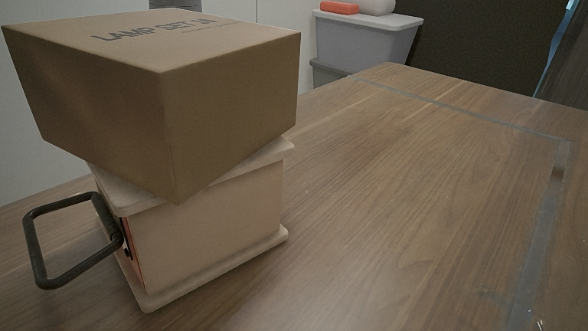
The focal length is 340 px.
<question>Please compute the straight-line distance between the cardboard box at [99, 98] and point [344, 115]. Reply in plain English.</question>
<answer>They're about 48.1 cm apart.</answer>
<question>I'm trying to figure out if the cardboard box at [99, 98] or the wooden box at [244, 202] is closer to the camera. Which? Reply in plain English.</question>
<answer>The cardboard box is closest.</answer>
<question>What's the camera's distance to the black handle at [122, 231]? Reply in plain English.</question>
<answer>That's 26.6 cm.</answer>
<question>I wonder if point [439, 243] is further away from the camera than point [191, 77].</question>
<answer>Yes</answer>
<question>Next, the distance between point [186, 172] and the black handle at [122, 231]. Reply in plain English.</question>
<answer>I get 9.5 cm.</answer>
